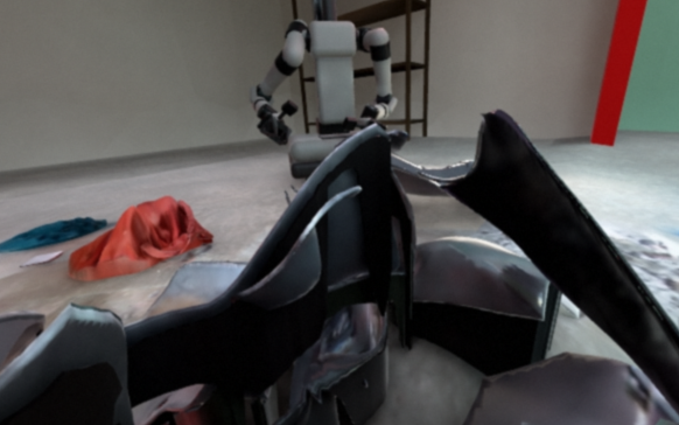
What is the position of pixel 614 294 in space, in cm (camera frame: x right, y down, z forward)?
(14.2, 4.1, 13.6)

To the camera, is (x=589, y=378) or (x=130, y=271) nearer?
(x=589, y=378)

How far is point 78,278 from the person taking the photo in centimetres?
61.7

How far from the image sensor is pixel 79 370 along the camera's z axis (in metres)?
0.100

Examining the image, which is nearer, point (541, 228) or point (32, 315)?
point (541, 228)

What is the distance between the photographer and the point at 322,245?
23.1cm

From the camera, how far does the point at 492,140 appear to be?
205mm

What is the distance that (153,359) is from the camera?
0.162 metres

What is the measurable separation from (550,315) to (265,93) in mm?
1314

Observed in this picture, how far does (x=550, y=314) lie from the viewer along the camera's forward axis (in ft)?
0.892

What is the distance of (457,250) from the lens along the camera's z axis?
1.050ft

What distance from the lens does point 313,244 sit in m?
0.165

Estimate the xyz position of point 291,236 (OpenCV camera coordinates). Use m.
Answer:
(-0.032, 0.015, 0.201)

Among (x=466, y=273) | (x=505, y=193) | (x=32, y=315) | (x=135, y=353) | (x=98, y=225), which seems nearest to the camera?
(x=135, y=353)

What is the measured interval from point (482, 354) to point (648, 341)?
0.202 m

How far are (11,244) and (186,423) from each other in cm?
91.2

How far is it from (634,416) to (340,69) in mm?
1310
